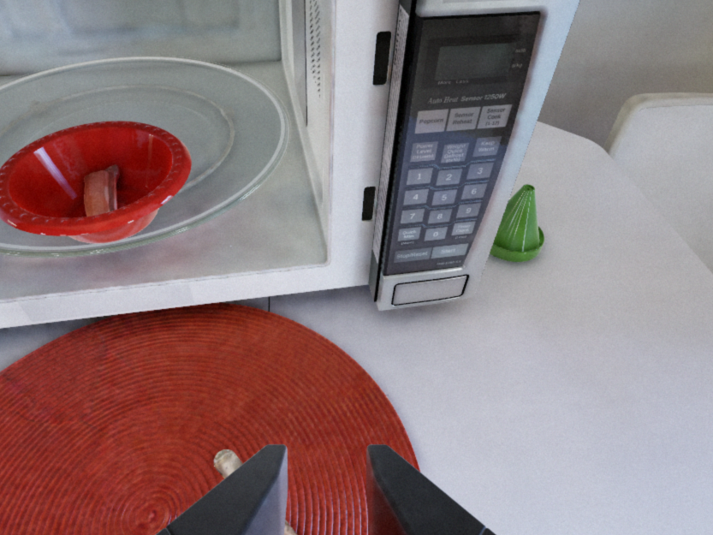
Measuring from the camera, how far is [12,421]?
1.129 feet

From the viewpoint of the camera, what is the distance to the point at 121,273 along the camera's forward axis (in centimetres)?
38.4

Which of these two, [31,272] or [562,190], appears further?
[562,190]

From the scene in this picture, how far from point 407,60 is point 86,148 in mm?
302

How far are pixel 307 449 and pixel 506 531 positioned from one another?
0.14 meters

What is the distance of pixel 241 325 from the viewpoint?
0.42 m

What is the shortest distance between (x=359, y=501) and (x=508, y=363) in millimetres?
174

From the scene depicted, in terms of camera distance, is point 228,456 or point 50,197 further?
point 50,197

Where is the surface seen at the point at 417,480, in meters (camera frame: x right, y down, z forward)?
(0.010, 0.034, 0.077)

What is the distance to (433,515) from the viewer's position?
0.07 meters

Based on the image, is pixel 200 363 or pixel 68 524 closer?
pixel 68 524

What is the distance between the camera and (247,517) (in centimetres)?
6.4

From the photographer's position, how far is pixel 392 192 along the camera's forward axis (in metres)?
0.33

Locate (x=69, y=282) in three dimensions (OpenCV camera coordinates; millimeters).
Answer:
(-232, 12, 373)

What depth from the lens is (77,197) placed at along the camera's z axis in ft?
1.34

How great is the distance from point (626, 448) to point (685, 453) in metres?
0.04

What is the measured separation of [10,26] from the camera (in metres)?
0.58
